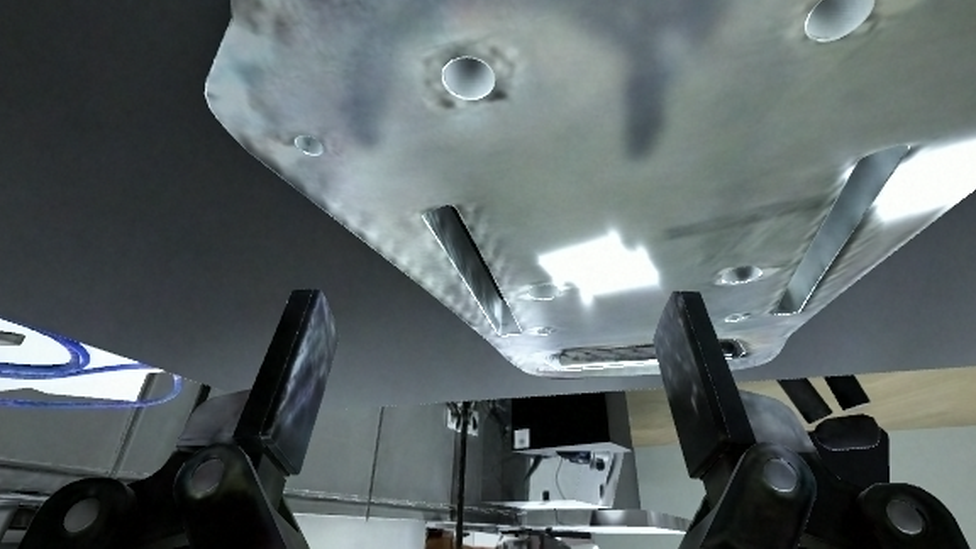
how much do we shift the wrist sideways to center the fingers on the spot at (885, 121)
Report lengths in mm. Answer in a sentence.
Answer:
Lining my fingers up with the spot at (885, 121) takes a sideways move of 86 millimeters to the right.
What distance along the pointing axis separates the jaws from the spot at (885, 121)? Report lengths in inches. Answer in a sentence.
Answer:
Counting only the direction the gripper points, the spot at (885, 121) is ahead of the jaw tips by 0.3 inches.
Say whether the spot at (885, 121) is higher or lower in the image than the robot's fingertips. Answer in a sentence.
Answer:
In the image, the spot at (885, 121) appears higher than the robot's fingertips.
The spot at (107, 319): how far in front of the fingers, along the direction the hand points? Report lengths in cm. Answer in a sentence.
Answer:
The forward distance from the fingertips along the tool axis to the spot at (107, 319) is 7.0 centimeters.
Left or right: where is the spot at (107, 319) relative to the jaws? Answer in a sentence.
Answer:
Measured against the claw, the spot at (107, 319) lies left.
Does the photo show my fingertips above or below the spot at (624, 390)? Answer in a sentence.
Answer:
The fingertips appear above the spot at (624, 390) in the photo.
